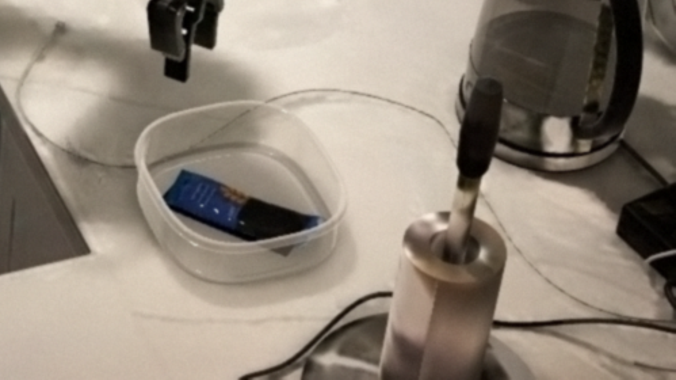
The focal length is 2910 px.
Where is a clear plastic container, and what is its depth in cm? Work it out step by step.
Position in the image: (203, 145)
Opposite edges: (143, 211), (339, 172)
Span in the image = √((339 - 143)² + (211 - 172)²) = 200 px
Physical span ≈ 17.4 cm
Depth = focal length × physical span / span in the image = 2910 × 17.4 / 200 = 253.2 cm
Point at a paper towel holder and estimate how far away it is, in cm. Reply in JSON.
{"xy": [482, 124], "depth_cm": 218.2}
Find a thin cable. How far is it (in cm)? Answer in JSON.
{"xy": [18, 92], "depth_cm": 264.0}
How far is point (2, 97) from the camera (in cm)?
264.9
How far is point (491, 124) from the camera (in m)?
2.183
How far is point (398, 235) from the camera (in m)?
2.550
